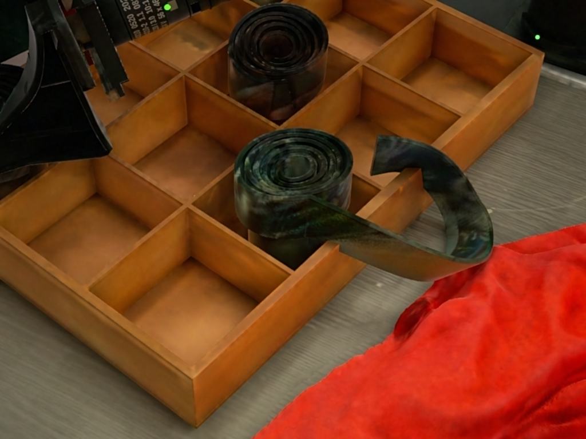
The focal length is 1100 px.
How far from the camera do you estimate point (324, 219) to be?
2.059 ft

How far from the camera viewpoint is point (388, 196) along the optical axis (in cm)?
66.4

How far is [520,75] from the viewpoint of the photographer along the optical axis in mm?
742

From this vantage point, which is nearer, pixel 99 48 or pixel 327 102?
pixel 99 48

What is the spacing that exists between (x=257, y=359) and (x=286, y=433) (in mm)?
48

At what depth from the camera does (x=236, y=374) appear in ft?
2.011

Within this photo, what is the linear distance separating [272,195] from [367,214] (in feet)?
0.209

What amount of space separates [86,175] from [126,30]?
11.8cm

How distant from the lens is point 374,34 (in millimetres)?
841

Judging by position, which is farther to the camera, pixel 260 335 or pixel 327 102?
pixel 327 102

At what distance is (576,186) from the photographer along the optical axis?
2.435ft

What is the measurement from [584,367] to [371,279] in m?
0.143

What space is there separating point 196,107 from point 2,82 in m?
0.132

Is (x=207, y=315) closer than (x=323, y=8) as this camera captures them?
Yes

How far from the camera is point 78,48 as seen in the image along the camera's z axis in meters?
0.572

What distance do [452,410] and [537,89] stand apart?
31.6 cm

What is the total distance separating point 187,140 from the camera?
758 millimetres

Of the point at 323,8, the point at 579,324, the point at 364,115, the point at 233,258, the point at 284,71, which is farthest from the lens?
the point at 323,8

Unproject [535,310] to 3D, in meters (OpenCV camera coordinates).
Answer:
(0.137, 0.051, 0.624)

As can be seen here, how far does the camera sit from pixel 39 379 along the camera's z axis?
24.72 inches

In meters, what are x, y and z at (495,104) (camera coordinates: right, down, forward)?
(0.134, -0.076, 0.730)

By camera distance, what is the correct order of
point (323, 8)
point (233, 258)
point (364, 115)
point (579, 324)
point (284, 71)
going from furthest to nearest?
1. point (323, 8)
2. point (364, 115)
3. point (284, 71)
4. point (233, 258)
5. point (579, 324)

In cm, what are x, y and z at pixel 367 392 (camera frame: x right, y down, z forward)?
(4.1, 9.6, 61.3)
